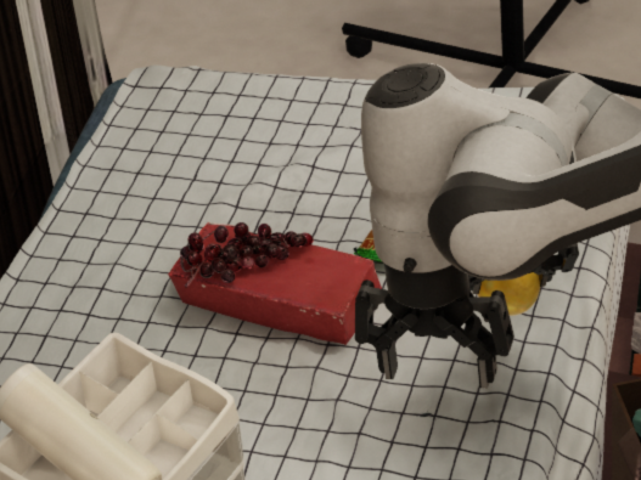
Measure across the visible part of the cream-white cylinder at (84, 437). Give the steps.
Physical size ~ 6.1 cm
Opposite edges: (59, 468), (99, 420)
Size in pixels = sqrt((99 - 59)**2 + (468 - 420)**2) = 62 px
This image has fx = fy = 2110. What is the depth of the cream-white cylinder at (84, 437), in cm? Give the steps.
Distance = focal length * physical size / size in pixels = 2110 * 6.1 / 62 = 207.6 cm
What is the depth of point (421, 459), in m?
2.335
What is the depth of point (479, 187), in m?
1.714
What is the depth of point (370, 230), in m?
2.655
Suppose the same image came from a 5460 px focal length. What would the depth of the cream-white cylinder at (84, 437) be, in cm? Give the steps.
Distance = focal length * physical size / size in pixels = 5460 * 6.1 / 62 = 537.2 cm
